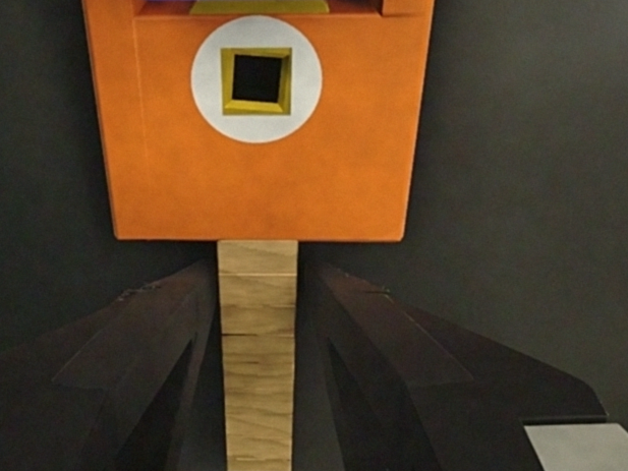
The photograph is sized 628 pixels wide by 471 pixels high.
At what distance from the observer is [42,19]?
0.128m

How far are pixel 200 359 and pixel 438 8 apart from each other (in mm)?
90

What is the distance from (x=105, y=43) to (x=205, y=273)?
0.180 feet

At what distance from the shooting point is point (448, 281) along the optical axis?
0.556 feet

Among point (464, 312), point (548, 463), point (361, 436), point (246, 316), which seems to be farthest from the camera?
point (464, 312)

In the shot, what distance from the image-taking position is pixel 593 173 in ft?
0.510

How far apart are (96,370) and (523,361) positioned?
0.200 feet

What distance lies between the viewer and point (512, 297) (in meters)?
0.173

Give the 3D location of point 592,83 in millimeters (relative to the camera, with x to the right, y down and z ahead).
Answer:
(58, -32, 144)

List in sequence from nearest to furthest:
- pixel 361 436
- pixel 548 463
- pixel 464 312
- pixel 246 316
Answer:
pixel 548 463
pixel 361 436
pixel 246 316
pixel 464 312

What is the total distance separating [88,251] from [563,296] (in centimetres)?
12.1

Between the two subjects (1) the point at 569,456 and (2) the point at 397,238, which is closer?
(1) the point at 569,456

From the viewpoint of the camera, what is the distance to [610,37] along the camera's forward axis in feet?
0.455

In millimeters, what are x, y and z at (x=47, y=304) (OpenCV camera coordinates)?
(-71, 19, 166)

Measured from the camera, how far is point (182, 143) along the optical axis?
12.9 centimetres

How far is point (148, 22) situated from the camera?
0.380 feet

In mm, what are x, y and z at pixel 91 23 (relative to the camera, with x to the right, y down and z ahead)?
(-41, -39, 115)

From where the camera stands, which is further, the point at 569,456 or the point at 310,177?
the point at 310,177

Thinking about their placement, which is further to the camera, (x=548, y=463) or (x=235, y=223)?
(x=235, y=223)

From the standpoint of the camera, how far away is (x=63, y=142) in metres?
0.142

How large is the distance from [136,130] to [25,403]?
6.3 centimetres

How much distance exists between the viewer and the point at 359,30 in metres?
0.120

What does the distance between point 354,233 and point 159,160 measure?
0.045 m
